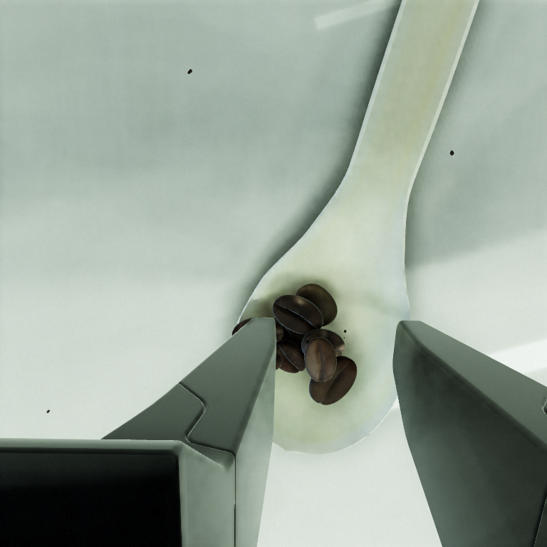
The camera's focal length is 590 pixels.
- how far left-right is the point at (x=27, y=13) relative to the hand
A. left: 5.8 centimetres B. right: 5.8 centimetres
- A
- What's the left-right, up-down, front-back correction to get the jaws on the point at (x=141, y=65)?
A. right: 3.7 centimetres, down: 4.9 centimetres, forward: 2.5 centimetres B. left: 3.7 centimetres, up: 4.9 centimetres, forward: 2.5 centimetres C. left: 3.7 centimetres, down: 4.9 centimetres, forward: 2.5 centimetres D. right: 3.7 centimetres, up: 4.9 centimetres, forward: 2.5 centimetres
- B
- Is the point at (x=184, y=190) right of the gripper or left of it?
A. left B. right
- A
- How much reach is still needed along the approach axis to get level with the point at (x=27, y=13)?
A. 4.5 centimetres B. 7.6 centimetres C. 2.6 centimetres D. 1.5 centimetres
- C
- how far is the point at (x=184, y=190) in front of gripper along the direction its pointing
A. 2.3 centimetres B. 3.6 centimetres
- A
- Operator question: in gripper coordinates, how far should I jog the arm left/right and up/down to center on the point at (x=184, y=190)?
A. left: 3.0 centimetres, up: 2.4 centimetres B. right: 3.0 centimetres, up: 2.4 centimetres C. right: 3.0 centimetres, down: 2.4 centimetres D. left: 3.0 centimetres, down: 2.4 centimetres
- A
